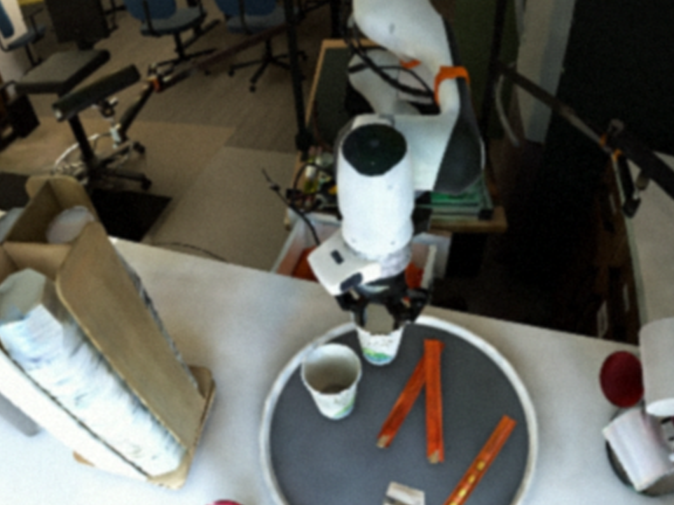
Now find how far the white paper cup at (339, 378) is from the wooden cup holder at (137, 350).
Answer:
approx. 34.4 cm
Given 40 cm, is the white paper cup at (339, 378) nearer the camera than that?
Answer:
no
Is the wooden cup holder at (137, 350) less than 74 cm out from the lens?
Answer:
yes
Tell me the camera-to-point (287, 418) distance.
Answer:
approx. 74.8 cm
